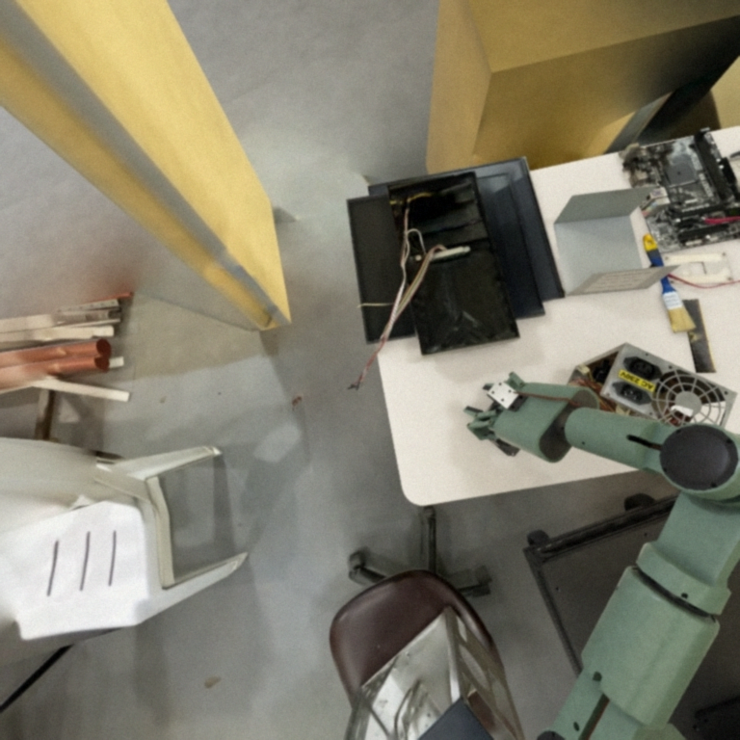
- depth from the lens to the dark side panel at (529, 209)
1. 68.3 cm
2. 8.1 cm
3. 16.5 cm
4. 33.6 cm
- 1.
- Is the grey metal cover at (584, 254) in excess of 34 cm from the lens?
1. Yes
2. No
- 1.
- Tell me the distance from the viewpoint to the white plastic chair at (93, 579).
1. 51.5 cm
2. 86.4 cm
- 2.
